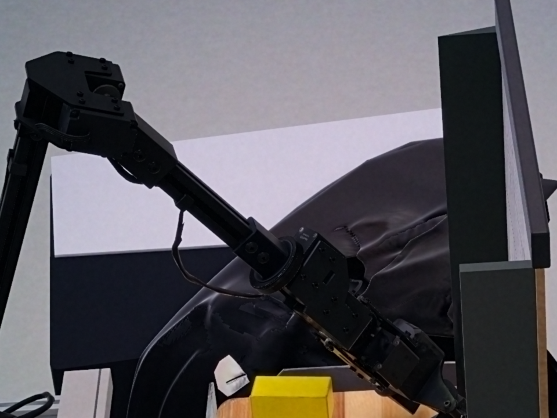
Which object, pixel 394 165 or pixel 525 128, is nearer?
pixel 525 128

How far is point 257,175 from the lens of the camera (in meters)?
2.154

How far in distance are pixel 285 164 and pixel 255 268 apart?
69.3cm

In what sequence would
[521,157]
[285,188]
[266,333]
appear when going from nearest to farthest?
[521,157] < [266,333] < [285,188]

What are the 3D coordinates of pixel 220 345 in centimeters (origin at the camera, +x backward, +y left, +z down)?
(-185.3, 5.2, 12.3)

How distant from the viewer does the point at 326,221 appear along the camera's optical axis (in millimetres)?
1961

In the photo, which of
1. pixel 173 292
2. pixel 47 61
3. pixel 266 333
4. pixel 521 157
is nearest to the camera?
pixel 521 157

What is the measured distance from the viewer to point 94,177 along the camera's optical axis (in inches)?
85.93

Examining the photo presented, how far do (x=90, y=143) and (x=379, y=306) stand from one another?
50.7 cm

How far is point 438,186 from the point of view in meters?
2.037

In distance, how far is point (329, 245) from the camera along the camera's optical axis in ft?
4.921

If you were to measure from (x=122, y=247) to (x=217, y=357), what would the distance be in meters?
0.238

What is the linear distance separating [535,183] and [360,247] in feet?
2.233

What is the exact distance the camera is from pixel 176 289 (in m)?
1.978

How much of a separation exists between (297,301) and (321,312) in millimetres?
32

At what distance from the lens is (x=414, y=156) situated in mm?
2114

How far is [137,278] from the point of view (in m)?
2.003

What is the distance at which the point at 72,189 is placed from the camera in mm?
2163

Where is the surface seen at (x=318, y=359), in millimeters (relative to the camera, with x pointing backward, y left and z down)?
(-1859, -36, 136)

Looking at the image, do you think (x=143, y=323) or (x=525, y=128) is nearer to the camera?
(x=525, y=128)

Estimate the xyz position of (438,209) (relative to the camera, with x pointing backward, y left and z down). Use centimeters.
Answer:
(-197.5, -15.4, 0.1)

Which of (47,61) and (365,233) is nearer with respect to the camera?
(47,61)

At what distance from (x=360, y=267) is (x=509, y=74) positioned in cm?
58.2
